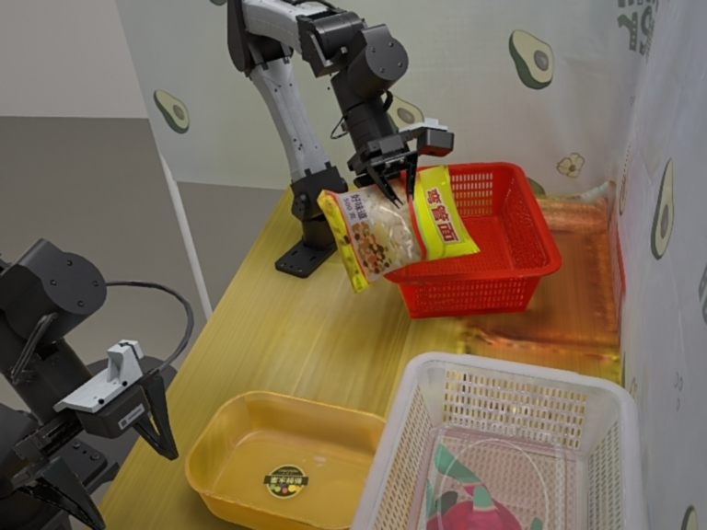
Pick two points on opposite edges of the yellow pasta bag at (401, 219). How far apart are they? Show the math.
Physical size ≈ 16.9 cm
Opposite edges: (337, 242), (454, 202)
Size in the image = √((454 - 337)² + (242 - 202)²) = 124 px
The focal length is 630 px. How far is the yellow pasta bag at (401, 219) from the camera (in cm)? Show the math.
Depth = focal length × physical size / size in the image = 630 × 16.9 / 124 = 85.9 cm
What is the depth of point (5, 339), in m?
0.533
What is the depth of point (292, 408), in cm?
78.8
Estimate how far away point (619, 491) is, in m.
0.614
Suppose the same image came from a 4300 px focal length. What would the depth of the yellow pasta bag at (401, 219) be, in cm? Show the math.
Depth = focal length × physical size / size in the image = 4300 × 16.9 / 124 = 586.0 cm
